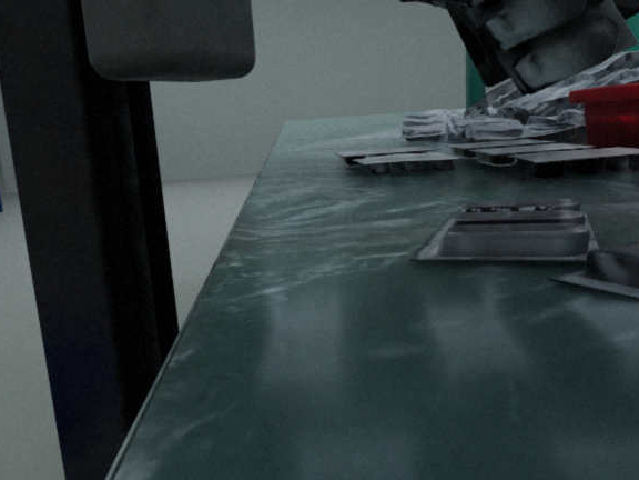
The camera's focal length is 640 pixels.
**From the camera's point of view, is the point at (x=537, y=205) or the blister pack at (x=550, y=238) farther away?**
point at (x=537, y=205)

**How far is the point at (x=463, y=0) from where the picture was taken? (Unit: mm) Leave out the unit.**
305

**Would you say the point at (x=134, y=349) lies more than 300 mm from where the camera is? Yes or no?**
yes

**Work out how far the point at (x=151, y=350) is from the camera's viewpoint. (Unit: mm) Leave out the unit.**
701

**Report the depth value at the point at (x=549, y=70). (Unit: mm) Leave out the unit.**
359

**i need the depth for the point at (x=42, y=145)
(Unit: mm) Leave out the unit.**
639

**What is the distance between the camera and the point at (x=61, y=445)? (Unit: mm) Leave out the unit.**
721

